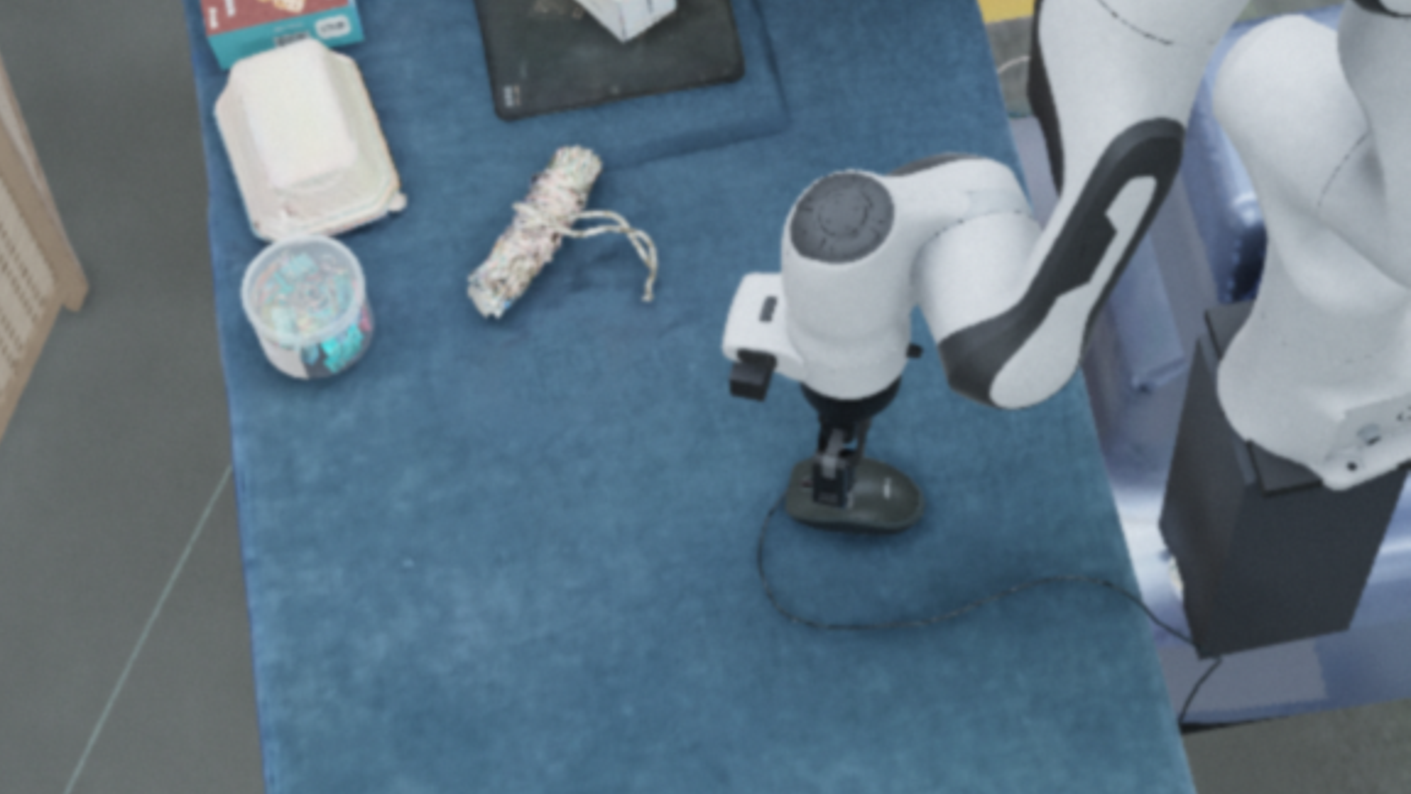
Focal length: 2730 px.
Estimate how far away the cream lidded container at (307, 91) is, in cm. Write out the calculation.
Real size ≈ 16.7 cm
Edges: (274, 49), (334, 227)
Size in the image = √((334 − 274)² + (227 − 49)²) = 188 px
Distance from the camera = focal length × real size ÷ size in the image = 2730 × 16.7 ÷ 188 = 242.5 cm
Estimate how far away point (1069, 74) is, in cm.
169.1
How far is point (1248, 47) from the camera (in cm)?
190.2
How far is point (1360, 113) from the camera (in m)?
1.857
